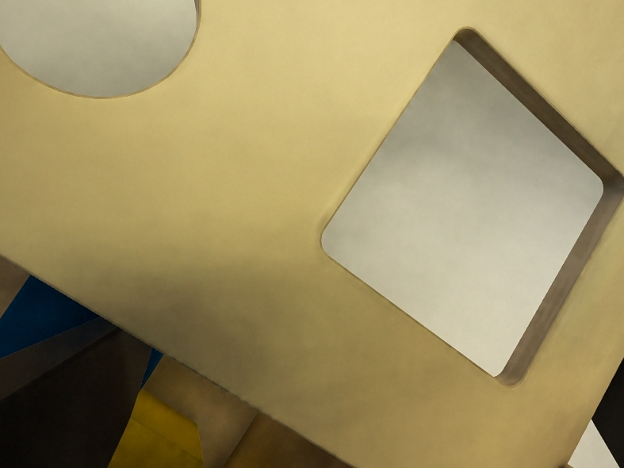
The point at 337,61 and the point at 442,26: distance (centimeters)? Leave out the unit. 1.5
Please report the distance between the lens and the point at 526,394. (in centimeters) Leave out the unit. 6.9
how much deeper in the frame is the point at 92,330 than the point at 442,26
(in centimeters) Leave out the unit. 2.6
